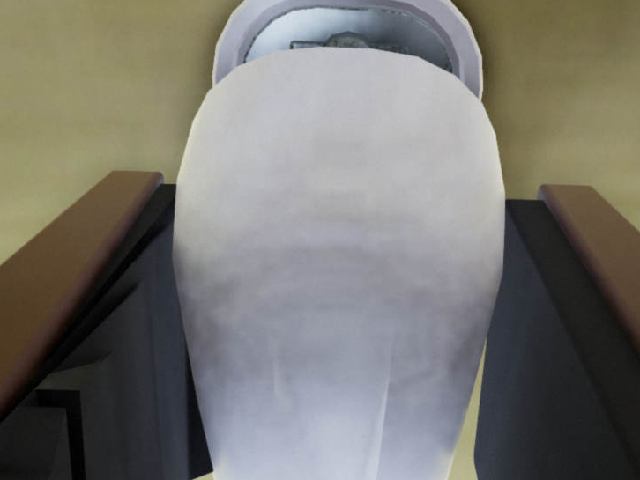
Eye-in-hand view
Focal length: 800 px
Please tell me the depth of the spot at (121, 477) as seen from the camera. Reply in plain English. The depth is 4.5 cm.
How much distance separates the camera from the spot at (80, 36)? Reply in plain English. Around 9.4 cm.
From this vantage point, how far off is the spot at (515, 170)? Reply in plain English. Somewhere near 9.9 cm.
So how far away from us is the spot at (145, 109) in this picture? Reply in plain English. Estimated at 9.8 cm.
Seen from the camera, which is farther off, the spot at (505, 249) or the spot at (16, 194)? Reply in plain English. The spot at (16, 194).
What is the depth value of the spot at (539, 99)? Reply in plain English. Its depth is about 9.5 cm.
